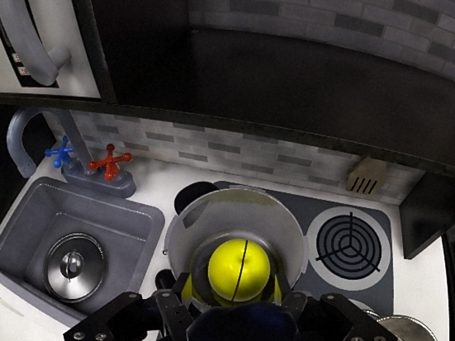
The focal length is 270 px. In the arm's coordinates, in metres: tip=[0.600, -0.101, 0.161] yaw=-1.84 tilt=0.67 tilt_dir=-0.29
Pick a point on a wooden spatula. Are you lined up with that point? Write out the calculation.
Wooden spatula: at (364, 170)
Where the gripper would land if lowered vertically: (233, 309)
Gap right in the picture ≈ 0.154 m
Gap up in the picture ≈ 0.138 m
Picture right, in the arm's axes = (cos(yaw), sin(yaw)) = (cos(-1.84), sin(-1.84)) = (-0.266, -0.964)
Picture up, in the arm's axes = (-sin(yaw), cos(yaw)) = (0.964, -0.266)
Move = gap right · picture right + gap up · picture up = 0.154 · (-0.266, -0.964) + 0.138 · (0.964, -0.266) = (0.092, -0.185) m
Goal = tip + move = (0.600, -0.101) + (0.092, -0.185) = (0.692, -0.286) m
Length of the move = √(0.092² + (-0.185)²) = 0.207 m
Lined up (within 0.02 m)? 0.207 ≥ 0.02, so no
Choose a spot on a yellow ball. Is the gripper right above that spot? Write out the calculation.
Yellow ball: at (225, 261)
Where the gripper would land if lowered vertically: (233, 309)
Gap right in the picture ≈ -0.008 m
Gap up in the picture ≈ 0.032 m
Picture right, in the arm's axes = (cos(yaw), sin(yaw)) = (cos(-1.84), sin(-1.84)) = (-0.266, -0.964)
Picture up, in the arm's axes = (-sin(yaw), cos(yaw)) = (0.964, -0.266)
Move = gap right · picture right + gap up · picture up = -0.008 · (-0.266, -0.964) + 0.032 · (0.964, -0.266) = (0.033, -0.001) m
Goal = tip + move = (0.600, -0.101) + (0.033, -0.001) = (0.633, -0.102) m
Length of the move = √(0.033² + (-0.001)²) = 0.033 m
Lined up (within 0.02 m)? 0.033 ≥ 0.02, so no
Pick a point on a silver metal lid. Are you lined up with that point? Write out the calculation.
Silver metal lid: at (69, 281)
Where the gripper would land if lowered vertically: (233, 309)
Gap right in the picture ≈ -0.245 m
Gap up in the picture ≈ 0.029 m
Picture right, in the arm's axes = (cos(yaw), sin(yaw)) = (cos(-1.84), sin(-1.84)) = (-0.266, -0.964)
Picture up, in the arm's axes = (-sin(yaw), cos(yaw)) = (0.964, -0.266)
Move = gap right · picture right + gap up · picture up = -0.245 · (-0.266, -0.964) + 0.029 · (0.964, -0.266) = (0.093, 0.228) m
Goal = tip + move = (0.600, -0.101) + (0.093, 0.228) = (0.693, 0.127) m
Length of the move = √(0.093² + 0.228²) = 0.246 m
Lined up (within 0.02 m)? 0.246 ≥ 0.02, so no
